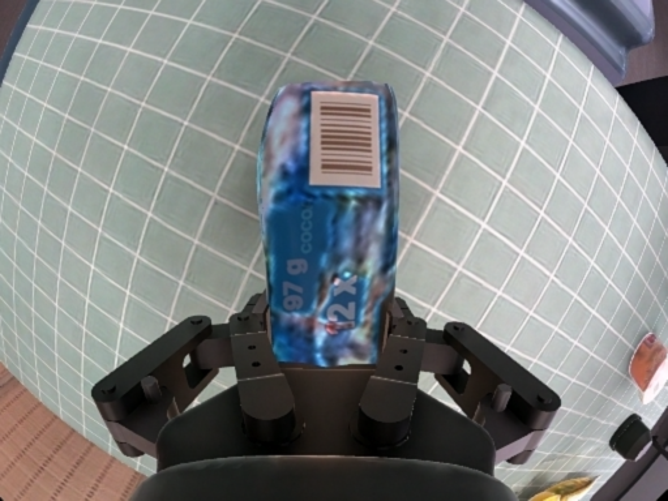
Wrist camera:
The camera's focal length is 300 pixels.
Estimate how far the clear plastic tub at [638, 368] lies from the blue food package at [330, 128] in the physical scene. approx 49.0 cm
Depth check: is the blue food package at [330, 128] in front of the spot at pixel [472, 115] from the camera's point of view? yes
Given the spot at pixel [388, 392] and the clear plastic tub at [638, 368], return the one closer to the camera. The spot at pixel [388, 392].
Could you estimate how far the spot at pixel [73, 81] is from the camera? Approximately 17.4 cm.
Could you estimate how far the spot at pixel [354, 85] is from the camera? The camera is 10.3 cm from the spot at pixel [354, 85].
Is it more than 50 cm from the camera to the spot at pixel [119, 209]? no
